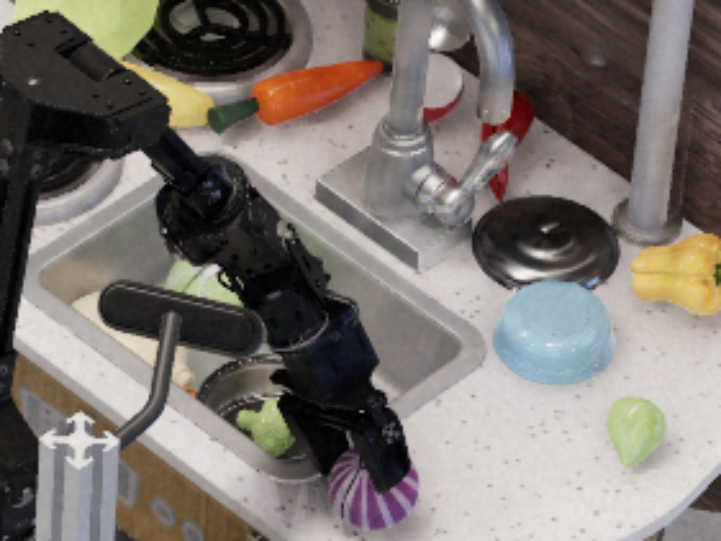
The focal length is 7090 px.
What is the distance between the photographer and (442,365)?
4.462m

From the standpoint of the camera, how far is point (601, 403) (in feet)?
14.472

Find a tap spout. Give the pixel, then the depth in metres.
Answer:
[406,85], 4.434 metres

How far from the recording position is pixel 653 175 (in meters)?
4.487

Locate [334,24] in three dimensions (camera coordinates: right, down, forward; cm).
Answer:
(-1.7, -16.2, 465.3)

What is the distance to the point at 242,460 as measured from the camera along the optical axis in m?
4.354

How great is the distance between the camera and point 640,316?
14.667 ft

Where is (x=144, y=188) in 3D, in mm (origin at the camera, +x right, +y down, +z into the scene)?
(-137, -52, 4523)

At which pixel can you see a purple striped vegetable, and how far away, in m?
(383, 514), 4.289 m

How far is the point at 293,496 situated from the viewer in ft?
14.224

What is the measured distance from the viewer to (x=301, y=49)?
4.616 meters

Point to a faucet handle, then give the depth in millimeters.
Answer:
[452, 193], 4462 millimeters

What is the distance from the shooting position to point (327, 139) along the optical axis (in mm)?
4571

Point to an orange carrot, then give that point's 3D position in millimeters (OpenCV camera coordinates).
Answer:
(306, 91), at (-35, -116, 4565)

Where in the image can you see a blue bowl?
[532, 342]

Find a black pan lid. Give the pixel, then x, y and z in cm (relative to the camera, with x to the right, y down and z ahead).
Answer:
(563,252), at (12.8, -1.1, 448.9)
